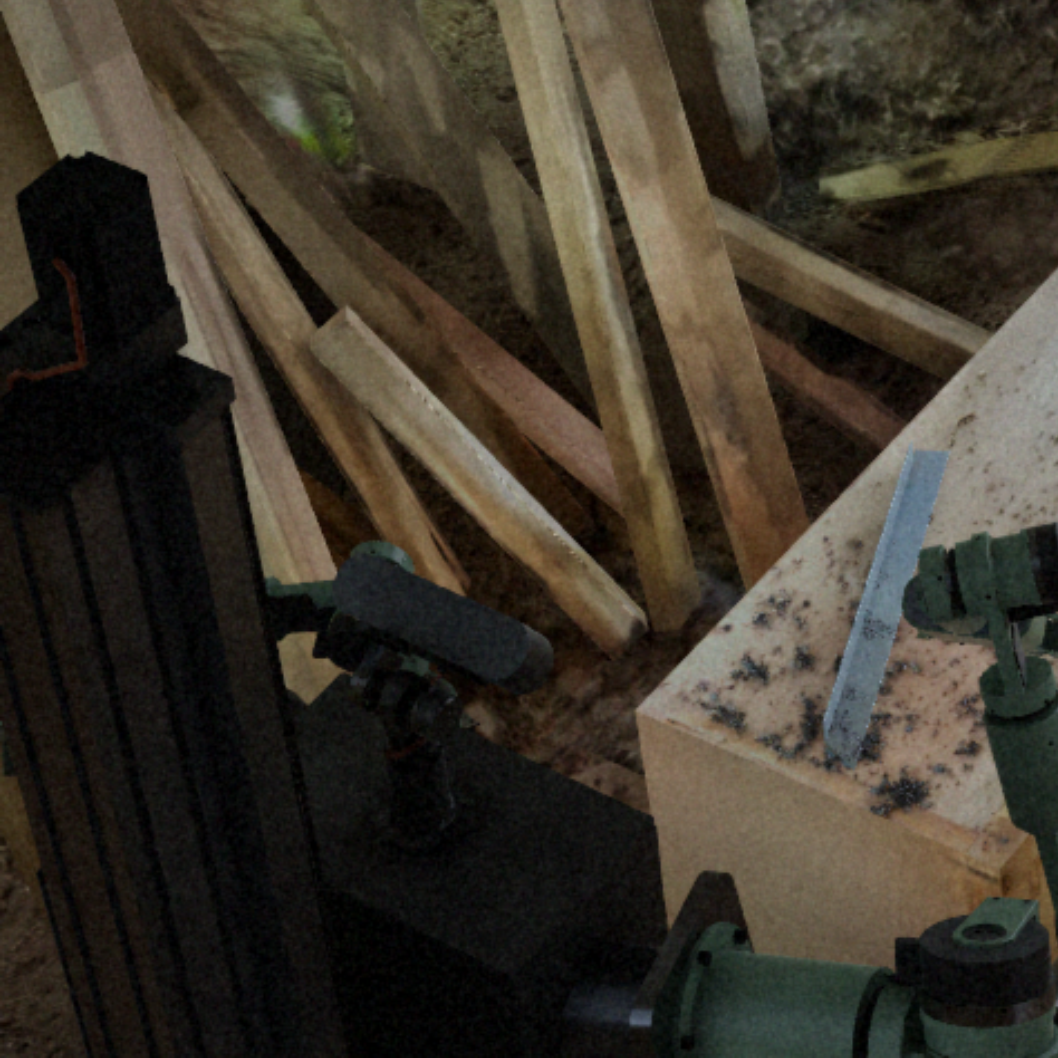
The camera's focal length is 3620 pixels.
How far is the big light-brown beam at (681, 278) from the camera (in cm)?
336.1
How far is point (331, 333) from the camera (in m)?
3.493
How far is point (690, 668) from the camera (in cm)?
302.8
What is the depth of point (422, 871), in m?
2.422
